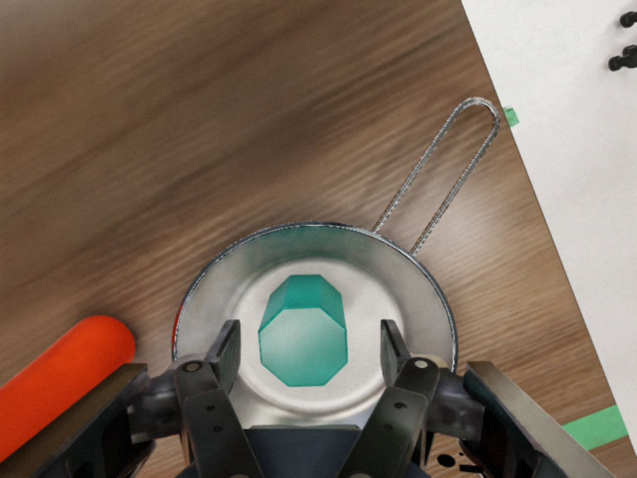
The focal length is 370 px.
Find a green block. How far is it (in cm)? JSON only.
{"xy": [313, 324], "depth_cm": 15.3}
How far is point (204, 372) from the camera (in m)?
0.121
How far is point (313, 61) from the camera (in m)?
0.168
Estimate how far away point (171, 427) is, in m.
0.121
